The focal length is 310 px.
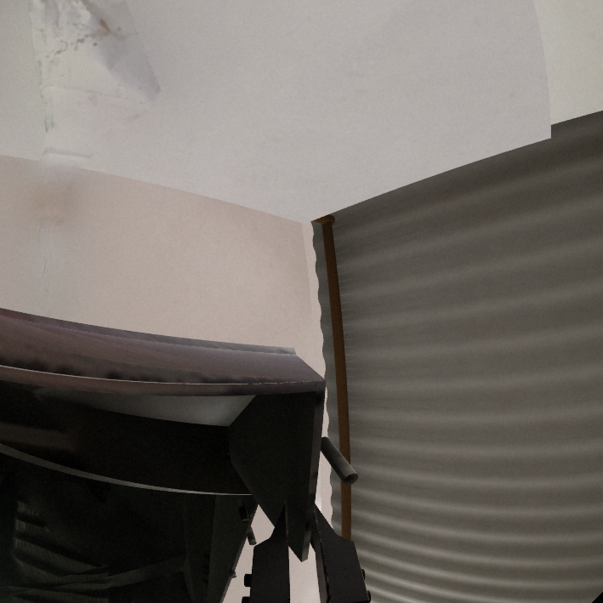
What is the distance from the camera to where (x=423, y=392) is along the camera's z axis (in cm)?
134.7

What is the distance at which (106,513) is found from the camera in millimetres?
407

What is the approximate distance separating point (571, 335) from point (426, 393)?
0.709 metres

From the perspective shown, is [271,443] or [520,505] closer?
[271,443]

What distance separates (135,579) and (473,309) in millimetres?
1400

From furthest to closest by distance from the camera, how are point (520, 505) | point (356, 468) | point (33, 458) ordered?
point (356, 468), point (520, 505), point (33, 458)

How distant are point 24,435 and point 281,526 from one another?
0.133 m

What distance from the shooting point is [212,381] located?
0.239 ft

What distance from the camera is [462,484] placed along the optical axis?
115.2 centimetres

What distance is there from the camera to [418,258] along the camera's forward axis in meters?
1.387

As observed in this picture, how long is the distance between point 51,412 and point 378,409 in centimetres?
154.9

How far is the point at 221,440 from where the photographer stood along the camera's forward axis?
6.53 inches

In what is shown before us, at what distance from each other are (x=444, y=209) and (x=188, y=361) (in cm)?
145.4

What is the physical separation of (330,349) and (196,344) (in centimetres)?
163.7

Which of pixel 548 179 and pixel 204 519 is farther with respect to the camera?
pixel 548 179

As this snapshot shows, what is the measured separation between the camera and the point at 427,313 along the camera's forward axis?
1.337 meters

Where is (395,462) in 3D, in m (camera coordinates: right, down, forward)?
(0.493, 0.827, 1.398)

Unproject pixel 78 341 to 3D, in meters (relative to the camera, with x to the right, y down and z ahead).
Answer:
(-0.062, 0.012, 0.071)

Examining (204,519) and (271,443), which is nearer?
(271,443)

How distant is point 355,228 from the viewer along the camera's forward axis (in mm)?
1606

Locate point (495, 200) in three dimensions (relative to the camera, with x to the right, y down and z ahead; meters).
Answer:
(0.858, -0.424, 1.120)

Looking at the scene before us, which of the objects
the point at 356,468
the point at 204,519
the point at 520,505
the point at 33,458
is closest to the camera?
the point at 33,458

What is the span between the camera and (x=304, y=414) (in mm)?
99
